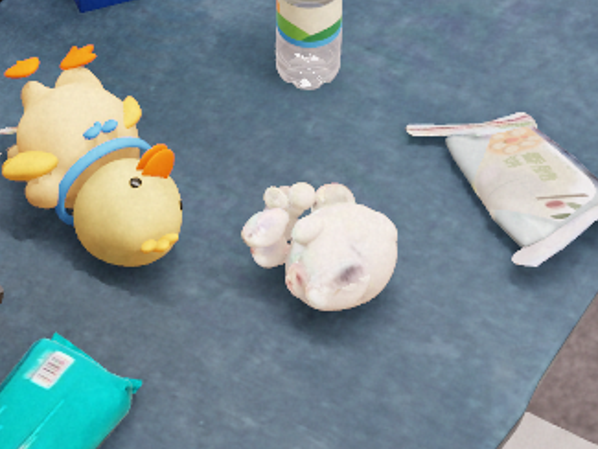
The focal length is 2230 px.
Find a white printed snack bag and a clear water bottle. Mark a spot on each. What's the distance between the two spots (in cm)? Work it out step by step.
White printed snack bag: pixel (508, 170), depth ≈ 207.4 cm
Clear water bottle: pixel (299, 28), depth ≈ 214.2 cm
Offset across the image ≈ 23.2 cm
Depth offset = 214.2 - 207.4 = 6.8 cm
Total distance = √(offset across the image² + depth offset²) = √(23.2² + 6.8²) = 24.2 cm
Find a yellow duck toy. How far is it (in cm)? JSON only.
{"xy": [94, 129], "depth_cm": 204.9}
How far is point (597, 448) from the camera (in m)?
2.731
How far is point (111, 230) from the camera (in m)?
2.026
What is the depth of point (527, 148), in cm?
208.9
